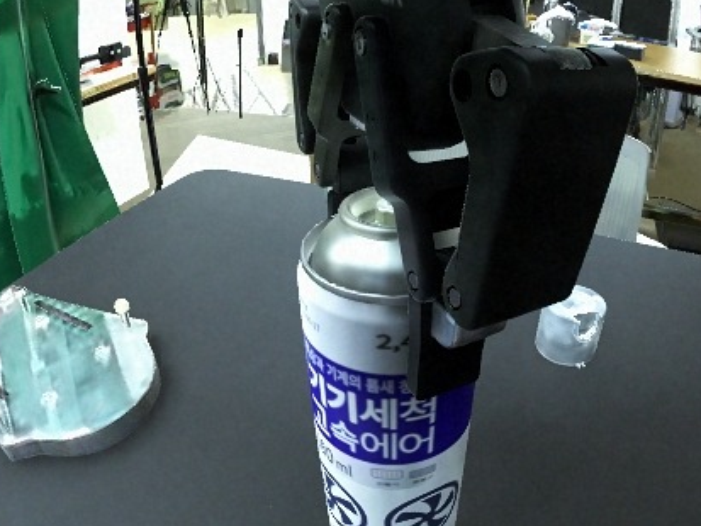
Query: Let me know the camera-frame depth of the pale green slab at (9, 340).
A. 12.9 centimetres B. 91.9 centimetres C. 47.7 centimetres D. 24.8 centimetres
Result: C
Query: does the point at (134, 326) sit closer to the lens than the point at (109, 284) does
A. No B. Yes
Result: B
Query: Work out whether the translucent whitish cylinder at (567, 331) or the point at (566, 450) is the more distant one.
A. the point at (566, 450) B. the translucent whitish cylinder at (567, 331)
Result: B
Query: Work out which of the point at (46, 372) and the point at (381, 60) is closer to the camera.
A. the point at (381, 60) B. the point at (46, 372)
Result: A
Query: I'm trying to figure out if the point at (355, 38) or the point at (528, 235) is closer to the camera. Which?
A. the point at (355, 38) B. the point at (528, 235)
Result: B
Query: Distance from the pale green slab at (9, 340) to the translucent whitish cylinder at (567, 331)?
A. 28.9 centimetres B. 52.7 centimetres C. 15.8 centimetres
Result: B
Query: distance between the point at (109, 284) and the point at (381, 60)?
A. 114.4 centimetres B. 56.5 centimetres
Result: B
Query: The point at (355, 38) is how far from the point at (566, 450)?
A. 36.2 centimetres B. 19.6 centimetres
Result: A
